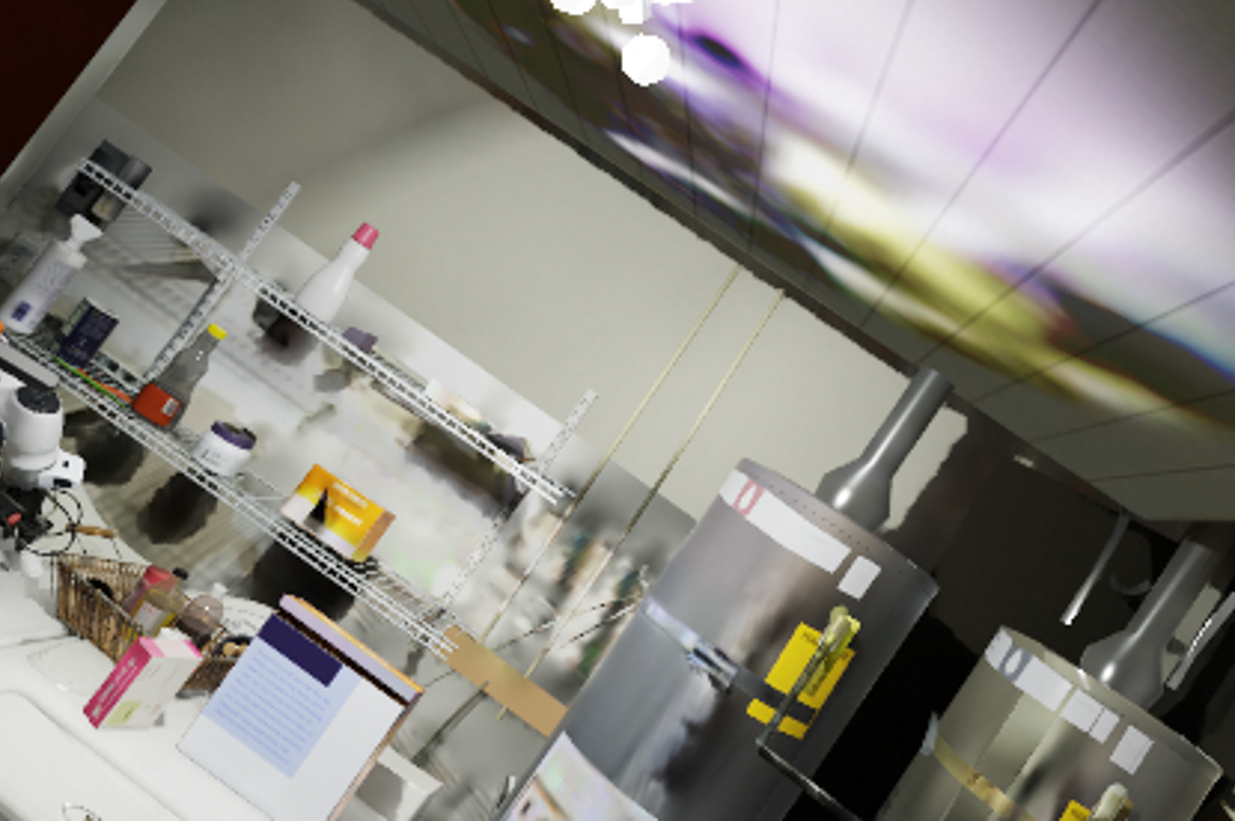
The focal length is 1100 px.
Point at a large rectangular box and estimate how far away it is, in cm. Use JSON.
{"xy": [310, 709], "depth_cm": 182.7}
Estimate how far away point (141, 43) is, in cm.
264.4
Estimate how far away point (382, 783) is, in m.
2.11
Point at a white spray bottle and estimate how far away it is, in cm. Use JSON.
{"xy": [52, 272], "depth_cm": 229.5}
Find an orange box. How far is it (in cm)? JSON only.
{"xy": [349, 530], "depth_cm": 225.2}
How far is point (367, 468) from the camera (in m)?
2.56
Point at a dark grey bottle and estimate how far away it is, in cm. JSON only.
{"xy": [162, 394], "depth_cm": 228.5}
